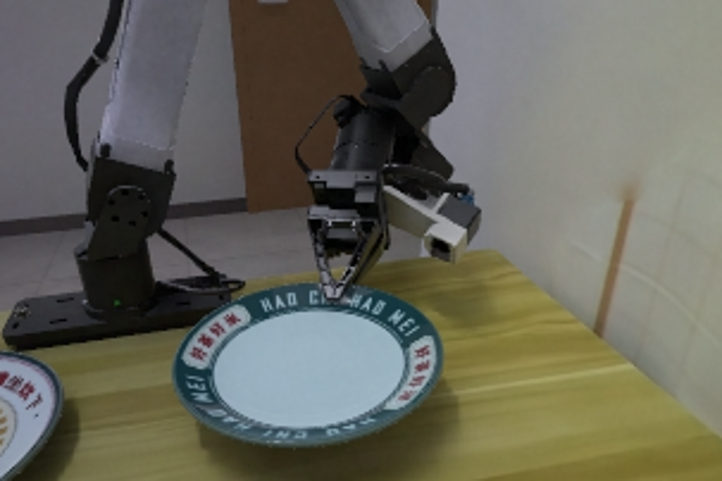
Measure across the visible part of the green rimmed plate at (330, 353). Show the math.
Physical size ~ 18.4 cm
Edge pixels: (172, 364), (443, 364)
Size in pixels = 443 - 172 = 271 px
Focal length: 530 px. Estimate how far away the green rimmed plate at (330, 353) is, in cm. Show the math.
Distance = focal length * physical size / size in pixels = 530 * 18.4 / 271 = 36.0 cm
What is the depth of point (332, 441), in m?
0.294
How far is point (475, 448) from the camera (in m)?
0.357
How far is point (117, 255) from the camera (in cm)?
44.2
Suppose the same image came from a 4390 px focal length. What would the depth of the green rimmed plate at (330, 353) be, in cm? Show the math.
Distance = focal length * physical size / size in pixels = 4390 * 18.4 / 271 = 298.1 cm
